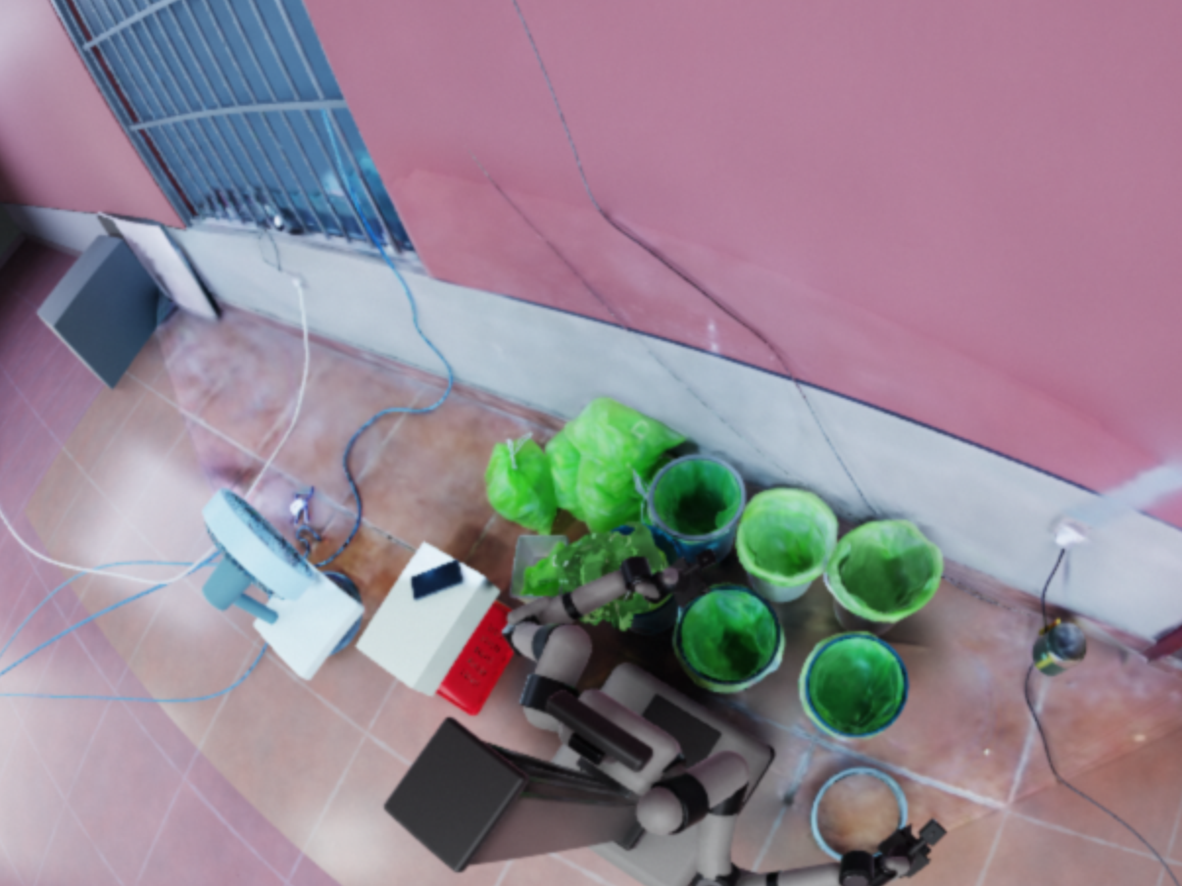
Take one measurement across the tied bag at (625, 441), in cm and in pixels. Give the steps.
Physical size: about 26.8 cm
Edge pixels: (580, 412), (655, 460)
Size in pixels = sqrt((655 - 580)^2 + (460 - 412)^2) = 89 px
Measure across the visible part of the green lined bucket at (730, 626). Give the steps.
Physical size: about 26.8 cm
Edge pixels: (684, 669), (771, 606)
Size in pixels = sqrt((771 - 684)^2 + (669 - 606)^2) = 107 px
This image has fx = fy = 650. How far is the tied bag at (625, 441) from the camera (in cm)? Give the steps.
Distance = focal length * physical size / size in pixels = 650 * 26.8 / 89 = 195.7 cm
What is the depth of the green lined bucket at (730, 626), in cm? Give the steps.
Distance = focal length * physical size / size in pixels = 650 * 26.8 / 107 = 162.8 cm
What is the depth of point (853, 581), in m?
1.834
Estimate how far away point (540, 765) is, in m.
0.854
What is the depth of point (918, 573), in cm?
161.2
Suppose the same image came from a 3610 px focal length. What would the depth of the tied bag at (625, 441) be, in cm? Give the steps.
Distance = focal length * physical size / size in pixels = 3610 * 26.8 / 89 = 1087.1 cm
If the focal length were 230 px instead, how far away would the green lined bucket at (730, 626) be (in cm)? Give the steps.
Distance = focal length * physical size / size in pixels = 230 * 26.8 / 107 = 57.6 cm
